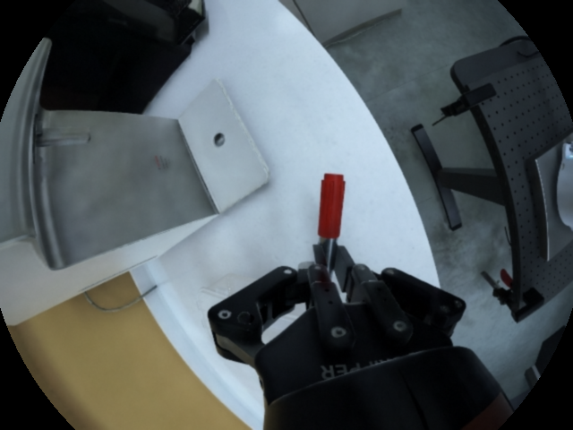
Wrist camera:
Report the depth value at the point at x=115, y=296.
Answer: around 366 mm
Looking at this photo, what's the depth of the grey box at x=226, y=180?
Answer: around 271 mm
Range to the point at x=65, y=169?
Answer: around 116 mm
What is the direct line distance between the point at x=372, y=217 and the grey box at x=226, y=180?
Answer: around 194 mm
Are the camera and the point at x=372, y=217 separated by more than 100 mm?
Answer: yes
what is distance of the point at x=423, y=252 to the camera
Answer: around 215 mm
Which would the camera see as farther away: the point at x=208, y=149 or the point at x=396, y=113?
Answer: the point at x=396, y=113
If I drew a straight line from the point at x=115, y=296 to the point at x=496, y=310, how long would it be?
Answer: around 1946 mm
